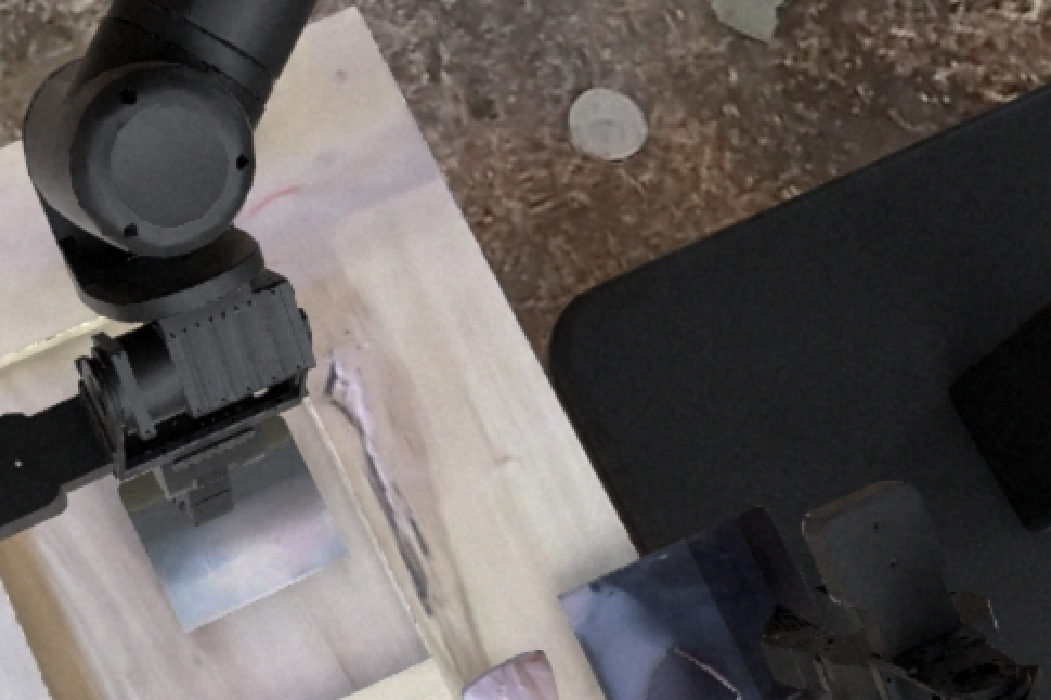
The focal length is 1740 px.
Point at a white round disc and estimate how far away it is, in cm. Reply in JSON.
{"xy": [592, 115], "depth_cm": 189.1}
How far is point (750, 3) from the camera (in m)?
1.937
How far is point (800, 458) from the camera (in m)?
1.490
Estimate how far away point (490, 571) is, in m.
1.038
